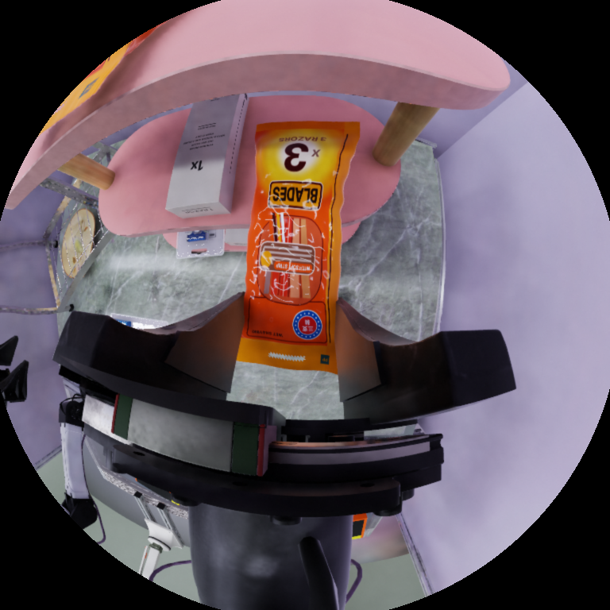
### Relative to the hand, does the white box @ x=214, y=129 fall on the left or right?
Left.

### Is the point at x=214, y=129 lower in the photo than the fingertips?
No.

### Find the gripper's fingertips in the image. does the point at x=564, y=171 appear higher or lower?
Higher.

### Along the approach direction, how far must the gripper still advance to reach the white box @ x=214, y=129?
Roughly 13.9 centimeters.

